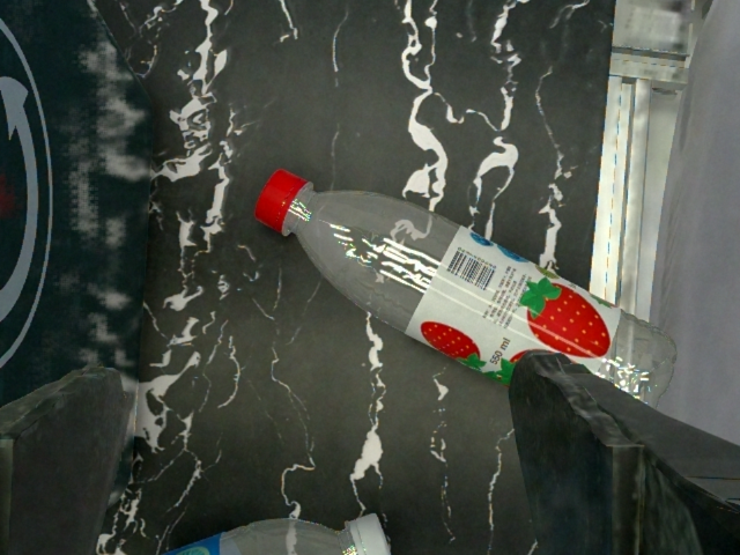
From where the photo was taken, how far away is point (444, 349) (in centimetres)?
43.6

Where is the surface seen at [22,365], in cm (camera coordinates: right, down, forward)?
(-12.5, 3.2, 30.2)

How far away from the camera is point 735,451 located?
9.2 cm

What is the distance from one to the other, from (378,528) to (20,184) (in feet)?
0.780

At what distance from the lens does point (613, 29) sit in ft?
1.653

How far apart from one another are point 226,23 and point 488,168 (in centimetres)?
18.1

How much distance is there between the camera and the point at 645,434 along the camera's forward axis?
3.86 inches

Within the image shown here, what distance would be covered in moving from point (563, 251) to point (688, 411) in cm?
11.0

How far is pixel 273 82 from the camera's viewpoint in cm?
50.2

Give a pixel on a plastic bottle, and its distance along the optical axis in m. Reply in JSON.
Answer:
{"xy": [475, 285], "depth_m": 0.416}

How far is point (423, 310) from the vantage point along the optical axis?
42.2cm

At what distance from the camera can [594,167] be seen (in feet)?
1.610

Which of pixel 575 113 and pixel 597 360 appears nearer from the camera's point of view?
pixel 597 360

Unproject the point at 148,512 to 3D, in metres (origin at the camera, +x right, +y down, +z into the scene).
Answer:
(-0.122, 0.130, 0.464)

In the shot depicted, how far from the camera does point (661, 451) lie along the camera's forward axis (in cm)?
9.2

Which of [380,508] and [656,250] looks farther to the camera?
[656,250]

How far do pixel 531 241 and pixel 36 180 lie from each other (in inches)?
10.95
